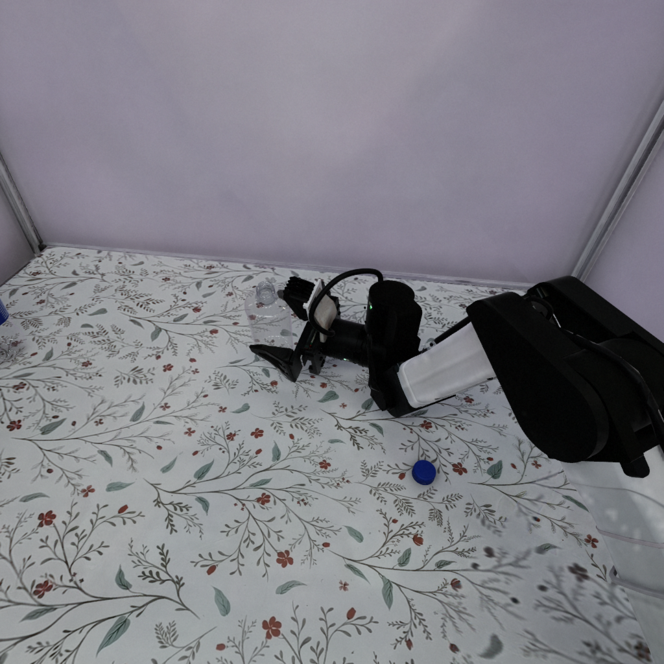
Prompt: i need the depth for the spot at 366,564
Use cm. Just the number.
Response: 44.6

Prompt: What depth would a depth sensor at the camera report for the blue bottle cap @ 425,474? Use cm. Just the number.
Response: 51.8

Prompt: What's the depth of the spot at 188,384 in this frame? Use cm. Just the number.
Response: 62.3

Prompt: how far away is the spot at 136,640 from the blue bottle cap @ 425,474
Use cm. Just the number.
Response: 35.3

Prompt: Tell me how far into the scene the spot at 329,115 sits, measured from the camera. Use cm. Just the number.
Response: 70.9

